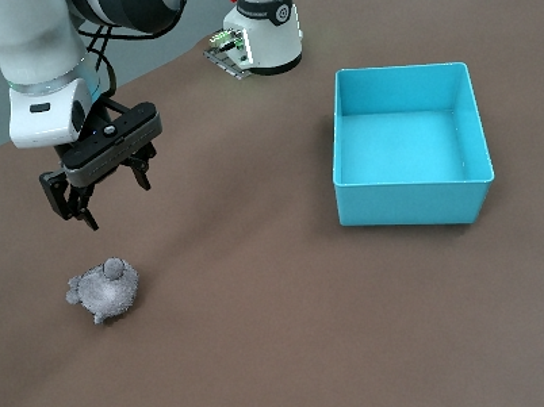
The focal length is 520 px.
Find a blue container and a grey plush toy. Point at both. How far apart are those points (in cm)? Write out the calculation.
Blue container: at (405, 165), depth ≈ 95.8 cm
Grey plush toy: at (107, 288), depth ≈ 78.7 cm
Offset across the image ≈ 54.0 cm
Depth offset = 95.8 - 78.7 = 17.1 cm
Distance = √(offset across the image² + depth offset²) = √(54.0² + 17.1²) = 56.6 cm
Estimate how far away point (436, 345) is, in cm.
73.4
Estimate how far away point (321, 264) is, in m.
0.849
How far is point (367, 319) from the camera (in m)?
0.774
